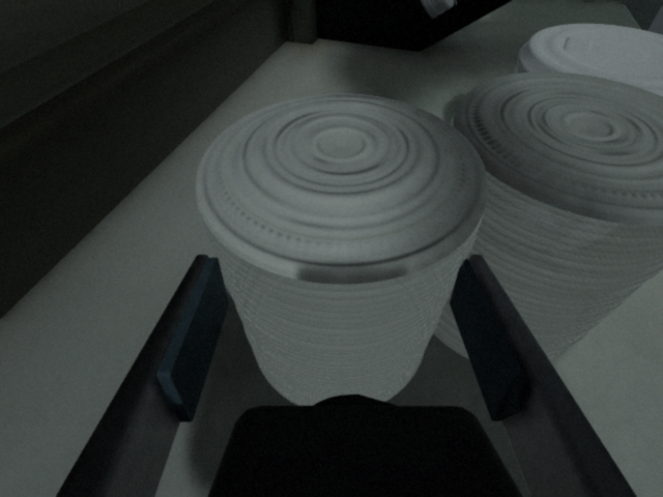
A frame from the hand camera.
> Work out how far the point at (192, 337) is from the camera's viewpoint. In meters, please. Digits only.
0.093
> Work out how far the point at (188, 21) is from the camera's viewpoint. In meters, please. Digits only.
0.305
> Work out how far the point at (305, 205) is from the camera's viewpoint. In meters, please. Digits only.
0.099
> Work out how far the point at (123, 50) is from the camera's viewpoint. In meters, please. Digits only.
0.209
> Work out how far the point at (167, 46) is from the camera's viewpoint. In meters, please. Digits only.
0.289
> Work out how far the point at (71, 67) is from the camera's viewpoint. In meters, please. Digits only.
0.183
